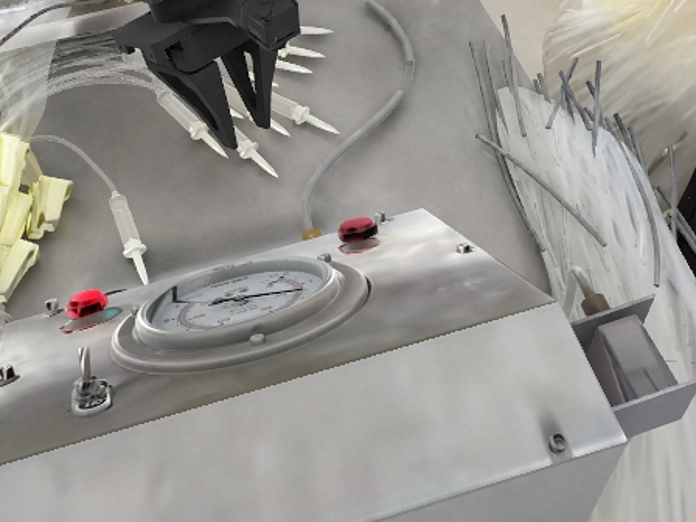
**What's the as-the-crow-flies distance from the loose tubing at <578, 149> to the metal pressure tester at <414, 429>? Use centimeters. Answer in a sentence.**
distance from the loose tubing at <578, 149> to the metal pressure tester at <414, 429> is roughly 38.5 cm

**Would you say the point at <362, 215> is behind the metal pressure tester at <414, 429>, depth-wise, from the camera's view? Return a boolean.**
True

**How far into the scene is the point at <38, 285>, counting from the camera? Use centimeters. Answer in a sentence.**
Looking through the camera, the point at <38, 285> is about 71.2 cm away.

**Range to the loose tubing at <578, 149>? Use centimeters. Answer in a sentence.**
The distance between the lens and the loose tubing at <578, 149> is 77.9 cm.

